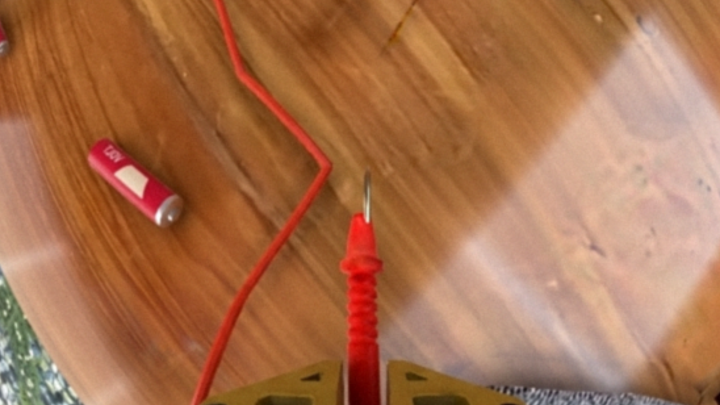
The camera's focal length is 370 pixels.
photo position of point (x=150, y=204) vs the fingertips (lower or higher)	higher
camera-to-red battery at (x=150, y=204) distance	120 millimeters
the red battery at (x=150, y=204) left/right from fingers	81 millimeters to the left
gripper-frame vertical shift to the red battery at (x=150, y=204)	30 millimeters up
